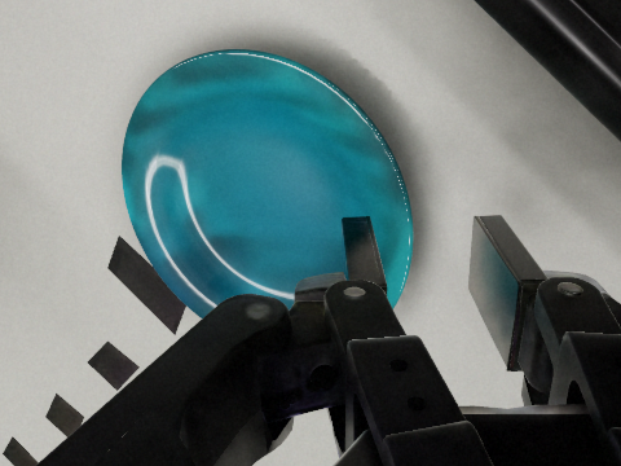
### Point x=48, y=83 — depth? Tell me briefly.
Roughly 9.4 inches.

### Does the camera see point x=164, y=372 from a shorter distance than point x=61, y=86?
Yes.

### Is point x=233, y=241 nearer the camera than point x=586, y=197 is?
No.

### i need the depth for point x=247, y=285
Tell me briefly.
9.2 inches, roughly.

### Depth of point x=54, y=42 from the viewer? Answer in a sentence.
I'd say 9.1 inches.

